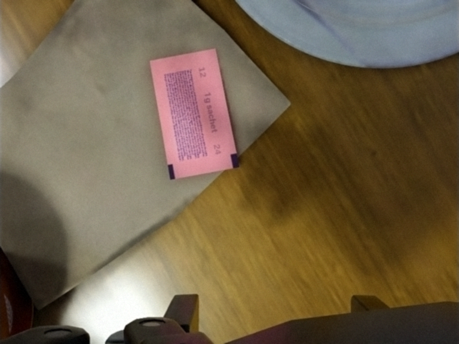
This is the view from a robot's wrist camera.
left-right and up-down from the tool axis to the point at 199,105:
2.8 centimetres to the left / 7.9 centimetres up
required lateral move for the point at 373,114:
Right
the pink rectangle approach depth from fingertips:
11.1 centimetres
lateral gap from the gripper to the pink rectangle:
2.8 centimetres to the left
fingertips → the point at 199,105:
13.9 centimetres
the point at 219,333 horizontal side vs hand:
Left
